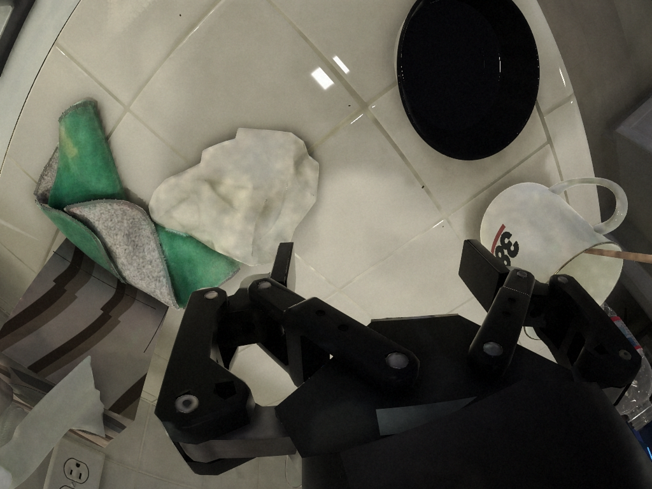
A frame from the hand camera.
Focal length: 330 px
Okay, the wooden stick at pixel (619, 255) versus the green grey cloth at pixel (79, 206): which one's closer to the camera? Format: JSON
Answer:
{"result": "wooden stick"}
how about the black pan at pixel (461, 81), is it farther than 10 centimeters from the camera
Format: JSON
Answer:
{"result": true}
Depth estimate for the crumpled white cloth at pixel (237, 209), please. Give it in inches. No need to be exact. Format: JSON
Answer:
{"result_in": 8}
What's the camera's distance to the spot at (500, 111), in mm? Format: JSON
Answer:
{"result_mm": 172}
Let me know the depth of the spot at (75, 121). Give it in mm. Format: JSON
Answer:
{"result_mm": 163}
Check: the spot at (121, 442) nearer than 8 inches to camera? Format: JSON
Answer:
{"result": false}
